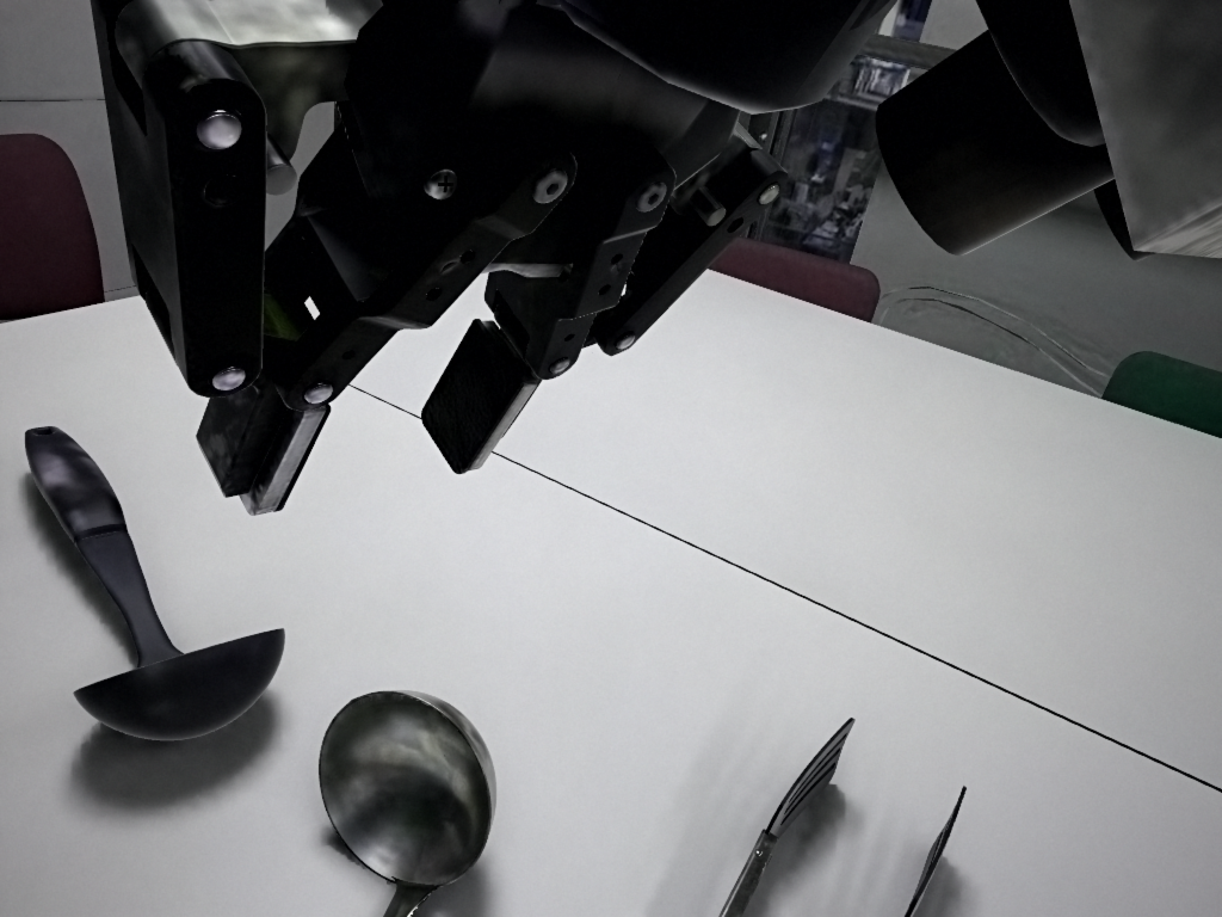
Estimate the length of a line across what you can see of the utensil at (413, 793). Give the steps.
True size ≈ 9.1 cm
Endpoints: (359, 696), (461, 877)
Size in pixels = √((461 - 359)² + (877 - 696)²) = 208 px
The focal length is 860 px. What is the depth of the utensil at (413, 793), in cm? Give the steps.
Distance = focal length · true size / size in pixels = 860 · 9.1 / 208 = 37.6 cm
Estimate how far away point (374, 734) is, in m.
0.410
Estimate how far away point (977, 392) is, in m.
1.107
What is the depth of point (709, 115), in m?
0.158
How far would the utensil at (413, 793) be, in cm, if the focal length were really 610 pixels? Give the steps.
Distance = focal length · true size / size in pixels = 610 · 9.1 / 208 = 26.7 cm
